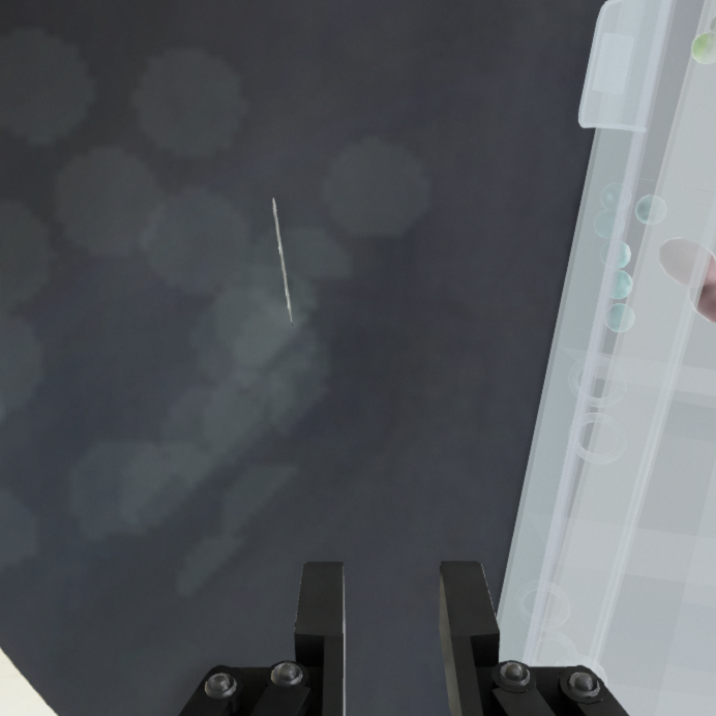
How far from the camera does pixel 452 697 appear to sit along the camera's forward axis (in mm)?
162

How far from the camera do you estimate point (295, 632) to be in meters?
0.16

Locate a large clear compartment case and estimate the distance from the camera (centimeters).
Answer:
(642, 40), 22.3 centimeters

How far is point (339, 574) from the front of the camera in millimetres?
177

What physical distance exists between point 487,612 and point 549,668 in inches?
0.52

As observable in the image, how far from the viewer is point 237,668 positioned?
6.13 inches

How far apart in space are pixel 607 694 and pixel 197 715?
0.200ft

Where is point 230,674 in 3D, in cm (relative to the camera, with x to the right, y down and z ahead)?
(-2.0, 4.9, 15.5)

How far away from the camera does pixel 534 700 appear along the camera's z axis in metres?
0.15

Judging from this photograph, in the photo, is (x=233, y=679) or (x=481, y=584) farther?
(x=481, y=584)

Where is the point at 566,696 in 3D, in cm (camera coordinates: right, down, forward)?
(3.1, 5.0, 15.1)

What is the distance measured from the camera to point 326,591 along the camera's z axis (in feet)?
0.57

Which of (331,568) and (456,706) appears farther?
(331,568)

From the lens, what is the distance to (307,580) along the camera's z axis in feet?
0.57

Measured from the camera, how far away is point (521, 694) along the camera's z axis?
0.15 m

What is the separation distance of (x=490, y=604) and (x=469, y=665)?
0.049 ft

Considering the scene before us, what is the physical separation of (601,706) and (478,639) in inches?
0.88

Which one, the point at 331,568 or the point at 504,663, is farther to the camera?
the point at 331,568
